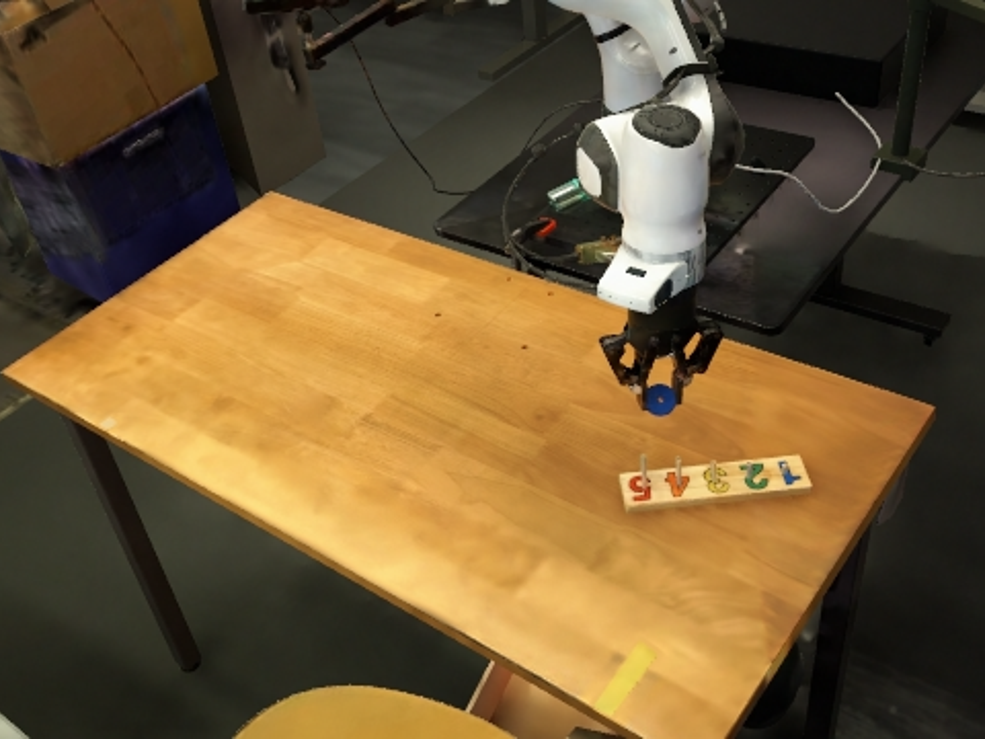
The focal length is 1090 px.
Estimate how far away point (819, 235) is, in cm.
166.9
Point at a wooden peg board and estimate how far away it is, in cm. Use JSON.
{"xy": [670, 481], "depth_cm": 130.6}
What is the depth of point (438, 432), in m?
1.45
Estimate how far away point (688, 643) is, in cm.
114.2
